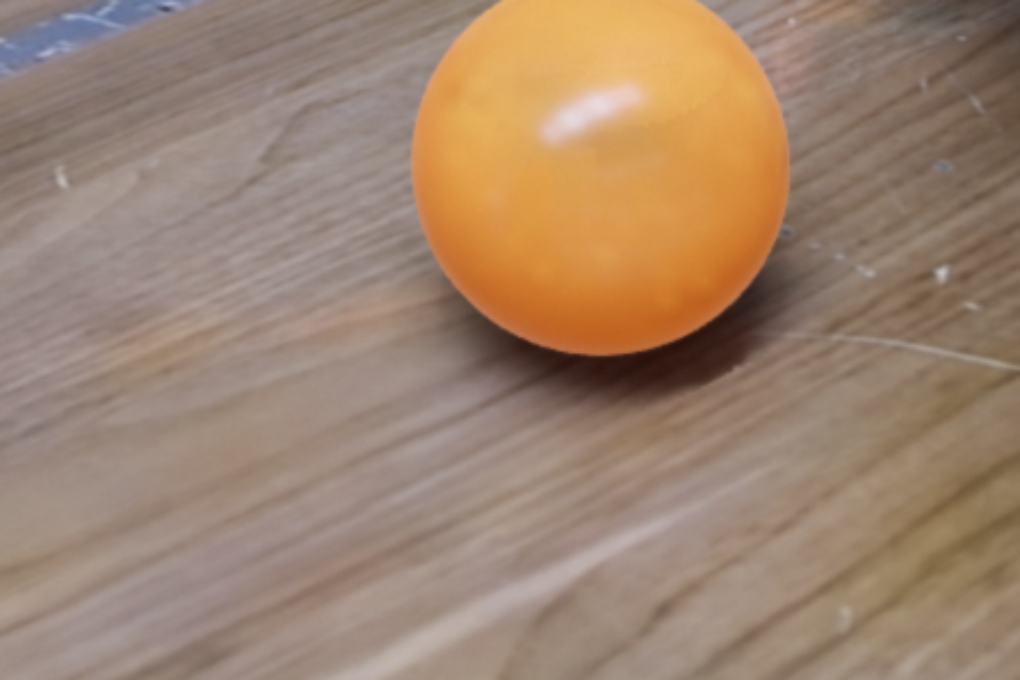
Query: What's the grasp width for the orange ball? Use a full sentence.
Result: A grasp on the orange ball requires a jaw opening of about 7.3 centimetres.
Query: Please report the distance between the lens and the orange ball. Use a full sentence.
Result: The distance between the lens and the orange ball is 29.7 centimetres.
